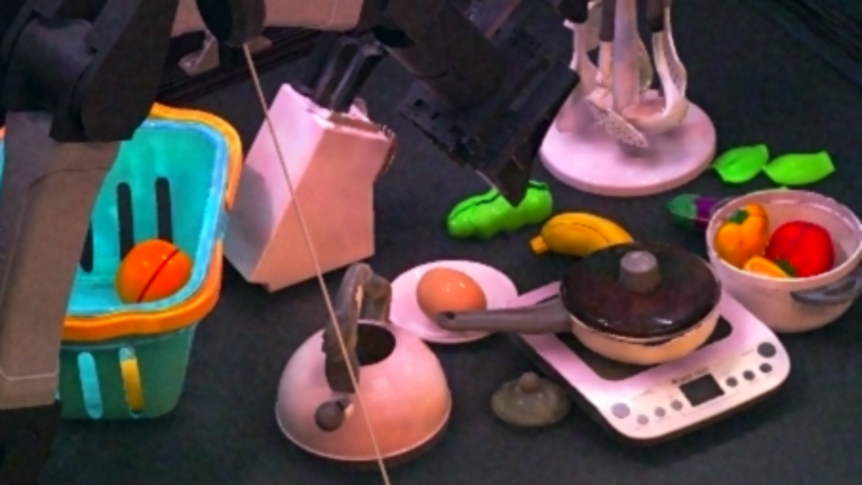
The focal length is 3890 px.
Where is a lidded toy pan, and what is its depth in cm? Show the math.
Pixel: (655, 299)
Edge pixels: (559, 291), (720, 291)
Size in the image = 720 - 559 = 161 px
Physical size ≈ 11.5 cm
Distance from the camera = focal length · physical size / size in the image = 3890 · 11.5 / 161 = 277.9 cm
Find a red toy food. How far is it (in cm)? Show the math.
Pixel: (777, 252)
Edge pixels: (780, 267), (794, 220)
Size in the image = √((794 - 780)² + (267 - 220)²) = 49 px
Physical size ≈ 3.7 cm
Distance from the camera = focal length · physical size / size in the image = 3890 · 3.7 / 49 = 293.7 cm
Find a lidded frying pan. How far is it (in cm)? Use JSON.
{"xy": [550, 314], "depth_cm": 279.8}
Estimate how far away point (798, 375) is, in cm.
283.0
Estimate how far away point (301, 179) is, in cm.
289.9
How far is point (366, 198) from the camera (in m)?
2.938
